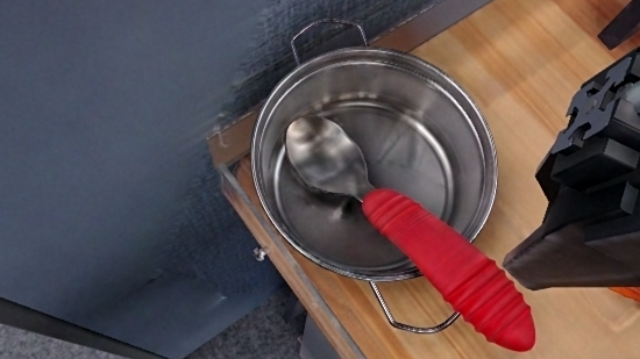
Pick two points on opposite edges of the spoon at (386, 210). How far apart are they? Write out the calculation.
Actual span ≈ 13.6 cm
Opposite edges: (288, 126), (535, 339)
Span in the image = √((535 − 288)² + (339 − 126)²) = 326 px
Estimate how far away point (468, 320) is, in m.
0.178
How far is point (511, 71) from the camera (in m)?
0.266
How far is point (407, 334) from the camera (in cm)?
21.8
